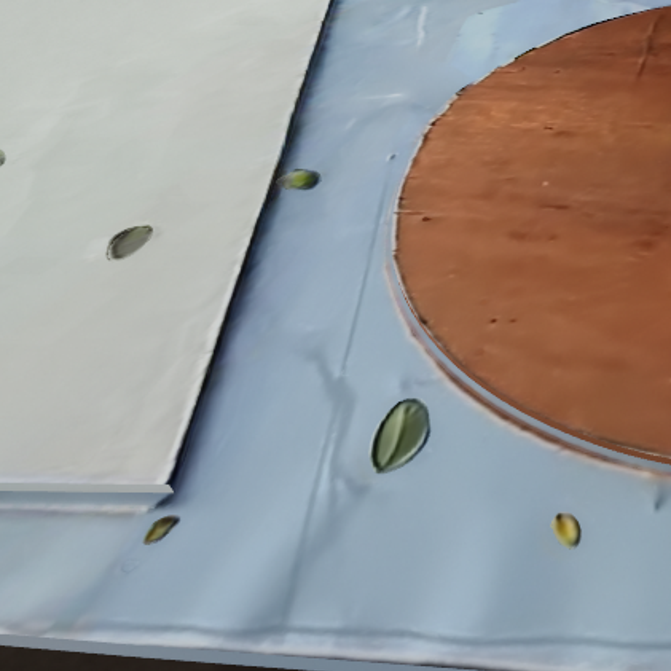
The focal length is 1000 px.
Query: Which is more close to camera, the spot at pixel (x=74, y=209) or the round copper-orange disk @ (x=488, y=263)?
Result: The round copper-orange disk @ (x=488, y=263)
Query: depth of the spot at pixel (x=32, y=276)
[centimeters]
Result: 84 cm
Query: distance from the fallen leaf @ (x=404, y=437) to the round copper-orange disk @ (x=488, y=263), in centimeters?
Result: 16 cm
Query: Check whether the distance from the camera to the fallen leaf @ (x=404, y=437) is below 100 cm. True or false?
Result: True
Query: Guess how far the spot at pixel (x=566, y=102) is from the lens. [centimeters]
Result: 83 cm
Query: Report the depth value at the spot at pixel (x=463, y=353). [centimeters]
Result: 69 cm
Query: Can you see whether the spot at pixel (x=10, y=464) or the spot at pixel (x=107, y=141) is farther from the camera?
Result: The spot at pixel (x=107, y=141)
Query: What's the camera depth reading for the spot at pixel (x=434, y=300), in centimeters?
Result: 72 cm
